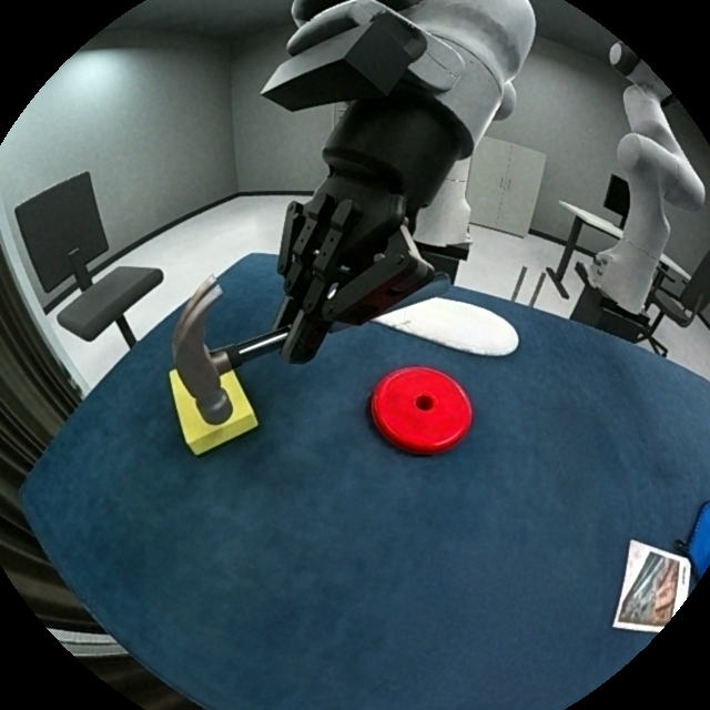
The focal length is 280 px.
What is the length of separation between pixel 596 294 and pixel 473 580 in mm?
646

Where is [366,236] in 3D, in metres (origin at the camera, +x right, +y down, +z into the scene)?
(0.006, -0.061, 0.137)

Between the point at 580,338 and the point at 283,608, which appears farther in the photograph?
the point at 580,338

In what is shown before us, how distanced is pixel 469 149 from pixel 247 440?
0.280 meters

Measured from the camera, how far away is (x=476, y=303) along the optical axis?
0.415 metres

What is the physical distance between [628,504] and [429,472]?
0.238 metres

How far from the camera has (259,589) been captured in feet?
0.472

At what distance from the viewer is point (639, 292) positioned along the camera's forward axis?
0.393 metres

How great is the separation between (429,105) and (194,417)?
0.281 meters

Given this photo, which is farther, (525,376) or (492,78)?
(525,376)

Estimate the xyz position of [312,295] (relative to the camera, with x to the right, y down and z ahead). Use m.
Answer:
(-0.025, -0.034, 0.161)

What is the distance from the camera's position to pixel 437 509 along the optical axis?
195mm

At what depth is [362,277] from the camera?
0.136m

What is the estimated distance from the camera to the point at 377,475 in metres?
0.218

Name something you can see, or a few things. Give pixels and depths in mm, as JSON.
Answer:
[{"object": "red round disc", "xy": [446, 404], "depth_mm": 253}]

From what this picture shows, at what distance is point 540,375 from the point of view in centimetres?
30.4

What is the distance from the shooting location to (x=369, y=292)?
13.2cm

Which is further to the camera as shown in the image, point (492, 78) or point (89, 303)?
point (89, 303)
